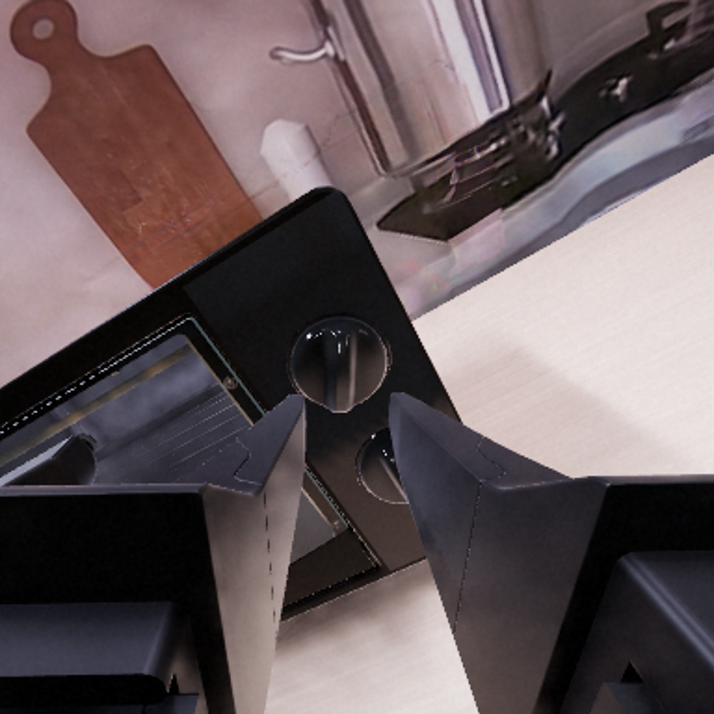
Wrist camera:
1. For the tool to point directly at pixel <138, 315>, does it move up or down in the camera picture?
Up
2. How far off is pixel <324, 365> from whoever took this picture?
138 mm
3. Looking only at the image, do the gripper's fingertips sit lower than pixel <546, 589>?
No
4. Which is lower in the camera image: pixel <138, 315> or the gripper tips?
The gripper tips
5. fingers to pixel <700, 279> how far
320 mm
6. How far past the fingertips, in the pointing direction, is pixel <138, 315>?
34 mm
